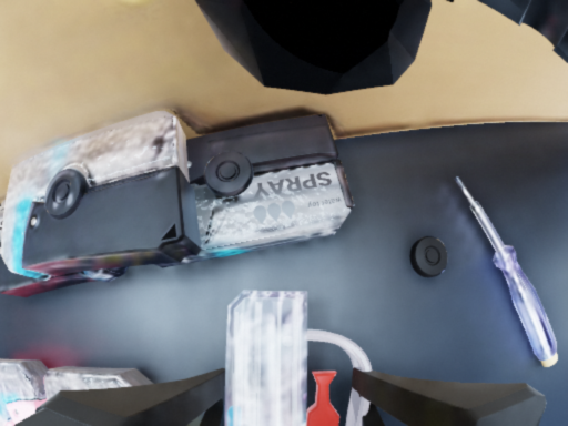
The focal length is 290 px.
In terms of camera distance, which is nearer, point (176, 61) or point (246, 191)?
point (176, 61)

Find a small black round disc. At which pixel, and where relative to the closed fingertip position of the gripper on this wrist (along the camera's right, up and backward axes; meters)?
[430,262], offset (0.068, 0.045, -0.024)

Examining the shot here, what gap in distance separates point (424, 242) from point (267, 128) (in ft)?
0.300

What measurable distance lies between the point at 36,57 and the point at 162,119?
0.176ft

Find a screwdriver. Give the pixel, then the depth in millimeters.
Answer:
(527,312), 110 millimeters

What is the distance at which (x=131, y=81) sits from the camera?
83 mm

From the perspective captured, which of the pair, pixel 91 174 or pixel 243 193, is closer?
pixel 91 174

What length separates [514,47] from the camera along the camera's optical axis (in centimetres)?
9.3

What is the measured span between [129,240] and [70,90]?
0.187 ft

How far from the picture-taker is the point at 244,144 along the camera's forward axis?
0.400 feet

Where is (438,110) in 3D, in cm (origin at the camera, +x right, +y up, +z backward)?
(8.7, 5.8, -14.0)

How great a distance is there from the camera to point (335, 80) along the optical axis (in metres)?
0.016

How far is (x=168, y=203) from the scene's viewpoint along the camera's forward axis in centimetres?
8.7

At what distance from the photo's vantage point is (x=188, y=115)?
4.27 inches

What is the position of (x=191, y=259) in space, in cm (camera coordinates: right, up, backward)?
(-3.9, -1.9, -11.6)

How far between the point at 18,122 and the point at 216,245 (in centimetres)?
9.6

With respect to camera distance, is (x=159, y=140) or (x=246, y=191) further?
(x=246, y=191)

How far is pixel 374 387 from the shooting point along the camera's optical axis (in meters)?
0.076

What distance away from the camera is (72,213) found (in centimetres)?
8.5
